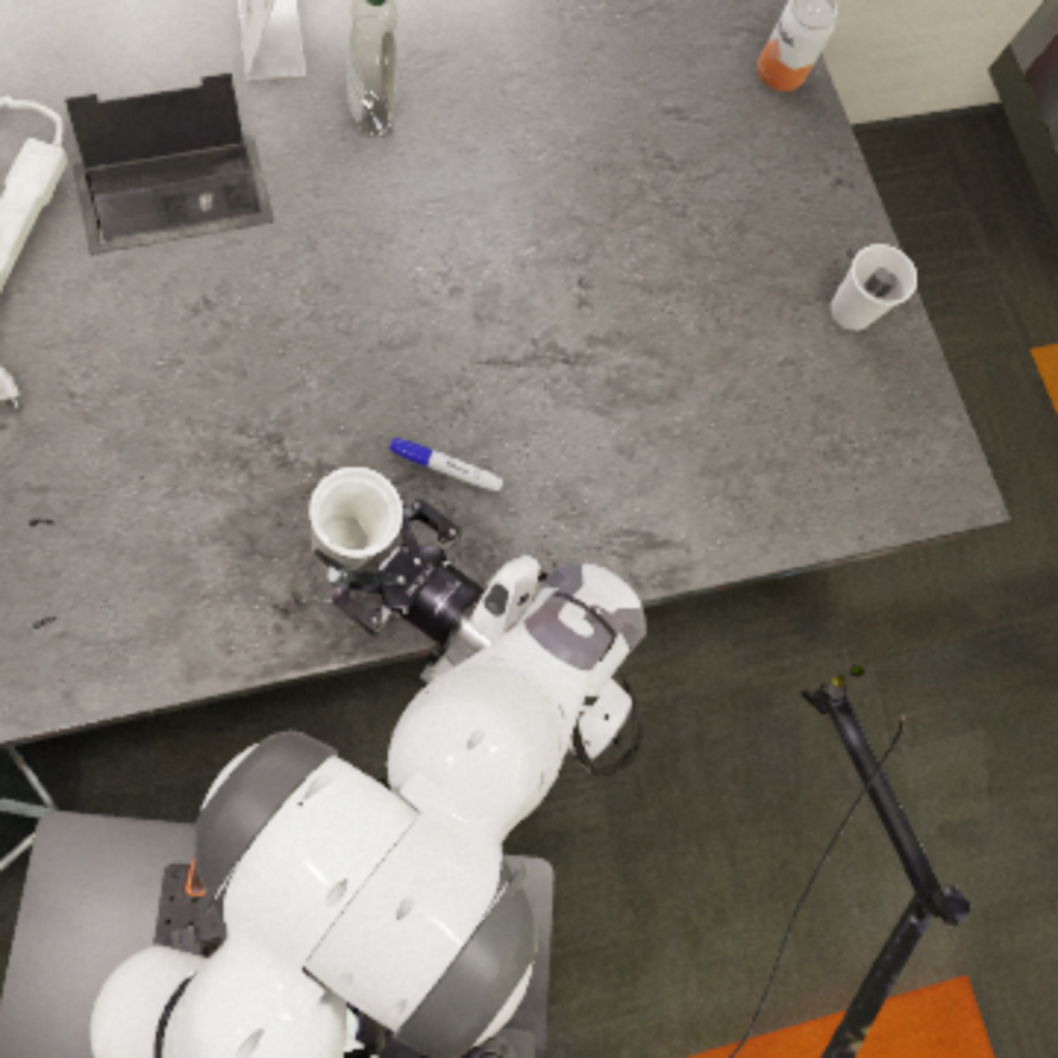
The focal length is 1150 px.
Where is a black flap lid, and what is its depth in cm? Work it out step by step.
Position in the image: (124, 116)
Edge pixels: (74, 133), (237, 108)
Size in the image = sqrt((237 - 74)**2 + (133 - 108)**2) = 165 px
True size ~ 20.0 cm
Distance = focal length * true size / size in the image = 1150 * 20.0 / 165 = 139.4 cm
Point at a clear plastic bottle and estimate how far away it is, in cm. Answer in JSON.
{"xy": [371, 104], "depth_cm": 141.6}
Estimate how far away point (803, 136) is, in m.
1.545
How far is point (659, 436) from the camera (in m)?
1.397
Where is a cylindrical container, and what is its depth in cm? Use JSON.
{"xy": [792, 51], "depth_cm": 148.7}
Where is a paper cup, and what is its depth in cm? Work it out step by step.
Position in the image: (371, 515)
Edge pixels: (333, 557), (376, 471)
Size in the image = sqrt((376 - 333)**2 + (557 - 471)**2) = 96 px
True size ~ 9.5 cm
Distance = focal length * true size / size in the image = 1150 * 9.5 / 96 = 113.8 cm
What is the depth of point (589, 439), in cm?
138.8
